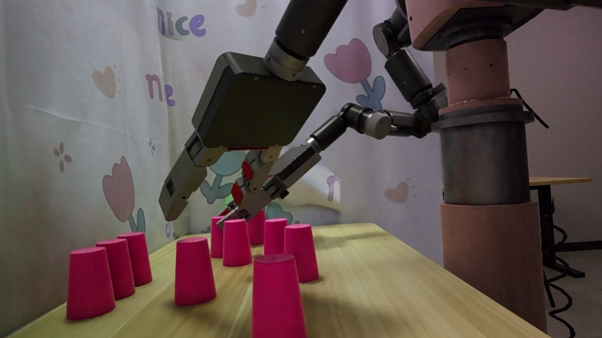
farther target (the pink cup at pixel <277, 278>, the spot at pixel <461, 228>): spot at pixel <461, 228>
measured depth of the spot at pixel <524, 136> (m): 0.593
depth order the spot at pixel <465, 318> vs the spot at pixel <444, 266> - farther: spot at pixel <444, 266>
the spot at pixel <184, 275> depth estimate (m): 0.495
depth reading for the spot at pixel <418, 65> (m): 0.984
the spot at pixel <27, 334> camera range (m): 0.430
